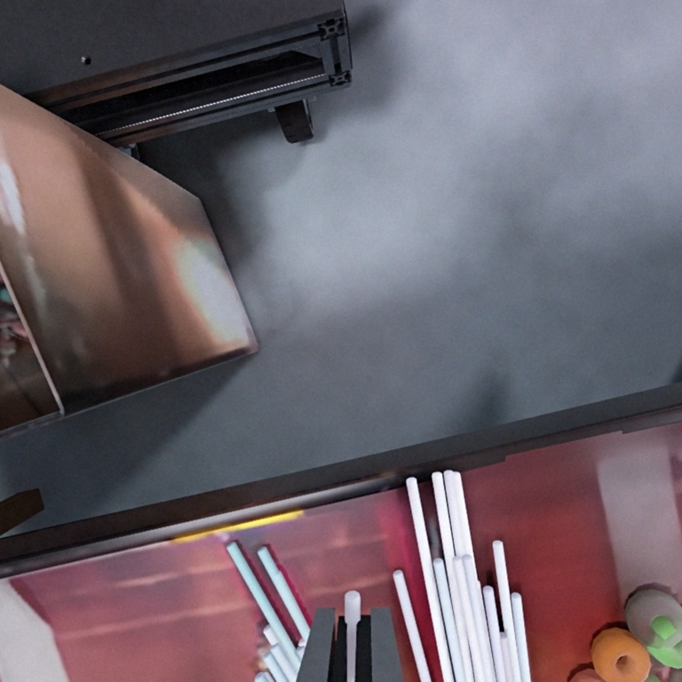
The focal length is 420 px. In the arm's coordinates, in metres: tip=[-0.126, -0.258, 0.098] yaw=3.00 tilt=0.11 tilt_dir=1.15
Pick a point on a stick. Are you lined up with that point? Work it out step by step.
Stick: at (404, 596)
Going straight down, the gripper lands at: (362, 515)
Error right in the image ≈ 0.014 m
Error up in the image ≈ -0.026 m
Image right, in the arm's axes = (cos(yaw), sin(yaw)) = (cos(3.00), sin(3.00)) = (-0.990, 0.141)
Image up, in the arm's axes = (-sin(yaw), cos(yaw)) = (-0.141, -0.990)
Move = error right · image right + error up · image up = 0.014 · (-0.990, 0.141) + (-0.026) · (-0.141, -0.990) = (-0.010, 0.028) m
Target = tip + move = (-0.126, -0.258) + (-0.010, 0.028) = (-0.136, -0.230) m
Distance to move = √((-0.010)² + 0.028²) = 0.030 m
Lined up (within 0.02 m)? 0.030 ≥ 0.02, so no
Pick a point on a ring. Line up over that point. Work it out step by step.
Ring: at (655, 599)
Going straight down, the gripper lands at: (362, 515)
Error right in the image ≈ 0.095 m
Error up in the image ≈ -0.024 m
Image right, in the arm's axes = (cos(yaw), sin(yaw)) = (cos(3.00), sin(3.00)) = (-0.990, 0.141)
Image up, in the arm's axes = (-sin(yaw), cos(yaw)) = (-0.141, -0.990)
Move = error right · image right + error up · image up = 0.095 · (-0.990, 0.141) + (-0.024) · (-0.141, -0.990) = (-0.091, 0.037) m
Target = tip + move = (-0.126, -0.258) + (-0.091, 0.037) = (-0.217, -0.221) m
Distance to move = √((-0.091)² + 0.037²) = 0.098 m
Already lined up (within 0.02 m)? 0.098 ≥ 0.02, so no
